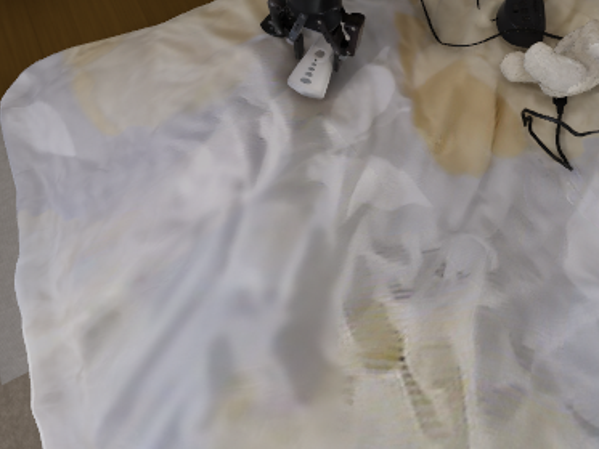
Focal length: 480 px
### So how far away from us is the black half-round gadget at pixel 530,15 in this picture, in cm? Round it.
73 cm.

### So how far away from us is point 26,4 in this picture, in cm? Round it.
206 cm.

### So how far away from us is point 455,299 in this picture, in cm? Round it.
58 cm.

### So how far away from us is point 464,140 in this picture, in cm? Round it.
69 cm.

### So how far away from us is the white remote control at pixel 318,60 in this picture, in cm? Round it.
75 cm.

